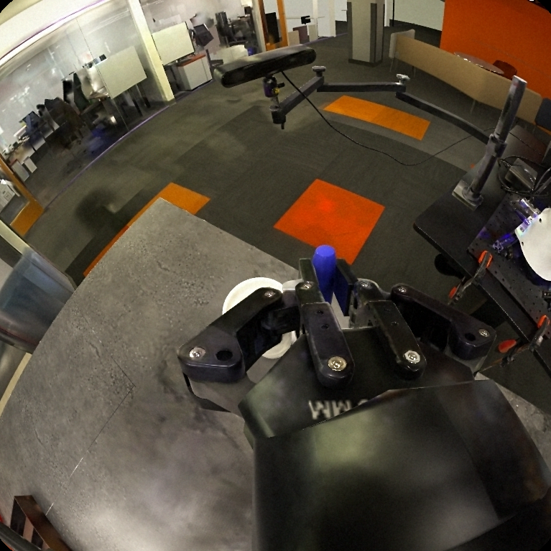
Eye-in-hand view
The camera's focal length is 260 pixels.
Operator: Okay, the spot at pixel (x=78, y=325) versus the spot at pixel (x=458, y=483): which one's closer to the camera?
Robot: the spot at pixel (x=458, y=483)
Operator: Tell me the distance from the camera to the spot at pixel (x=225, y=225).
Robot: 191.2 centimetres
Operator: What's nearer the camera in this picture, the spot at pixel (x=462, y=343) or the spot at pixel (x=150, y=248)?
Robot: the spot at pixel (x=462, y=343)
